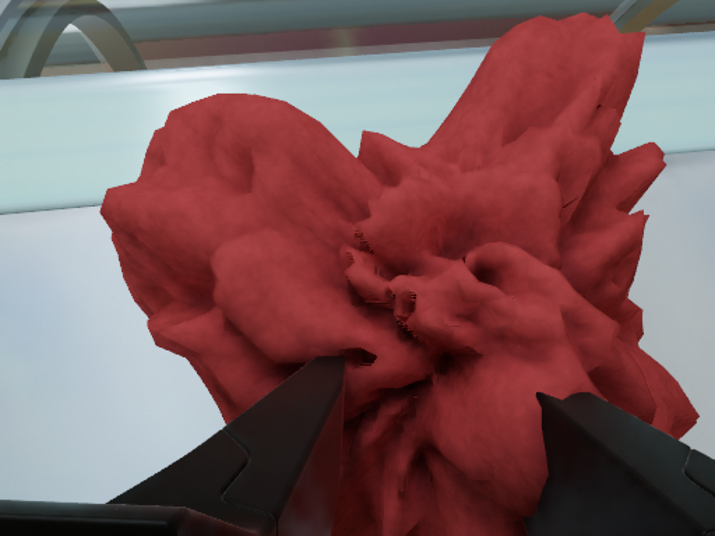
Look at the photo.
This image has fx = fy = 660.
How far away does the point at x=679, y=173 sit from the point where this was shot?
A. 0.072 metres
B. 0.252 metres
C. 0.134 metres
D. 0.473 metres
B. 0.252 metres
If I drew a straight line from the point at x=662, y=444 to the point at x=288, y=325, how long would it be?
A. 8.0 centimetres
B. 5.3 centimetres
B. 5.3 centimetres
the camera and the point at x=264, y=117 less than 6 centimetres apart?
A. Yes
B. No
B. No
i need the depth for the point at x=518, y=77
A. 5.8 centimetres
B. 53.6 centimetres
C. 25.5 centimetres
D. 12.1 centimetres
D. 12.1 centimetres
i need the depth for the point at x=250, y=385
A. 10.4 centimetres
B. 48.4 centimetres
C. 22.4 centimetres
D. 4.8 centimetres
A. 10.4 centimetres
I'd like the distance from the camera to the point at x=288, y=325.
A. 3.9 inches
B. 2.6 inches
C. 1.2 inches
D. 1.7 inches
A. 3.9 inches
